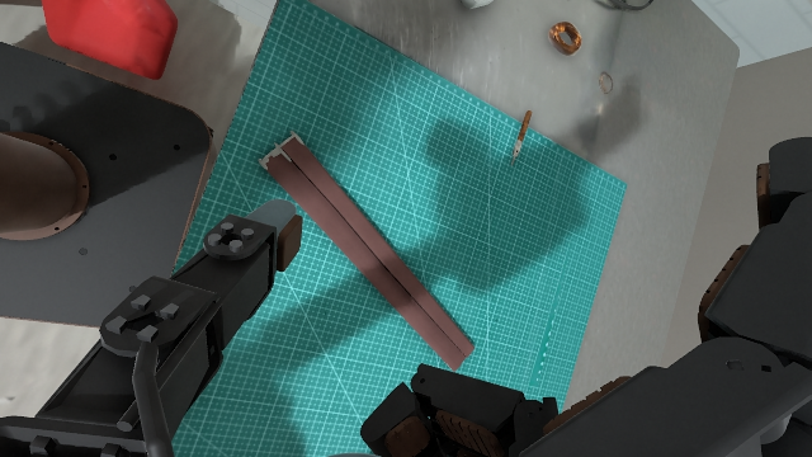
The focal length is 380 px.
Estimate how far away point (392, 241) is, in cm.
36.6
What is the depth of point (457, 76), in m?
0.389
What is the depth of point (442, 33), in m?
0.379
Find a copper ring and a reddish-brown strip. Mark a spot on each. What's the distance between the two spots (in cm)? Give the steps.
Copper ring: pixel (557, 29), depth ≈ 42.2 cm
Reddish-brown strip: pixel (382, 267), depth ≈ 35.8 cm
Offset in the image plane ≈ 31.8 cm
Depth offset = 42.2 - 35.8 = 6.4 cm
Distance = sqrt(offset in the image plane^2 + depth offset^2) = sqrt(31.8^2 + 6.4^2) = 32.4 cm
